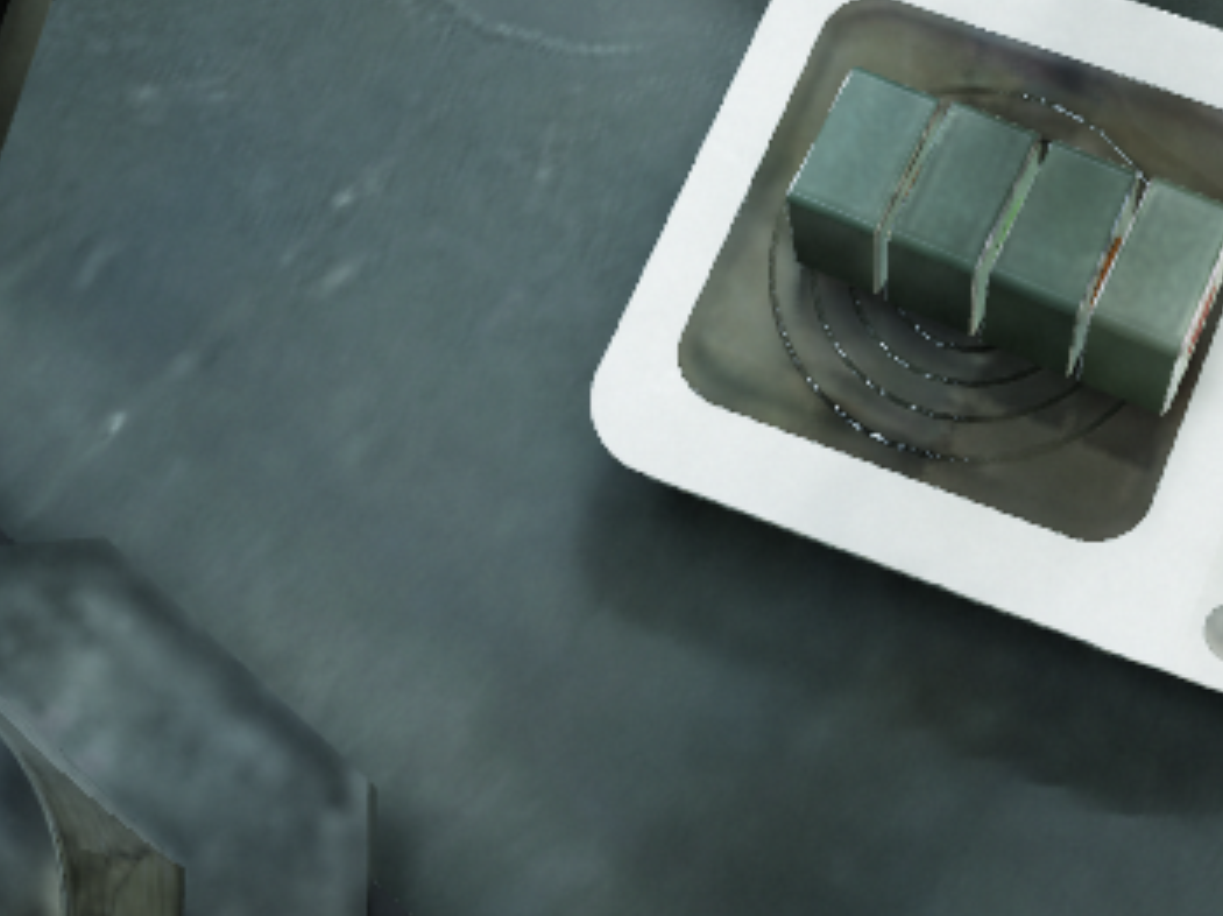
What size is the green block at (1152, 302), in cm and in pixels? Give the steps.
Actual size ≈ 5.0 cm
Edges: (1114, 394), (1199, 193)
Apparent size = sqrt((1199 - 1114)^2 + (394 - 193)^2) = 218 px
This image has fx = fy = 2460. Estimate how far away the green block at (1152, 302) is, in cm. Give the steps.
Depth = focal length * actual size / apparent size = 2460 * 5.0 / 218 = 56.4 cm
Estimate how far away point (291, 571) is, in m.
0.58
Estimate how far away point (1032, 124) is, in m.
0.58
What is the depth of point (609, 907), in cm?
54.5
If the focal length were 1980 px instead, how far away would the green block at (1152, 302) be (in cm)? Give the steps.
Depth = focal length * actual size / apparent size = 1980 * 5.0 / 218 = 45.4 cm
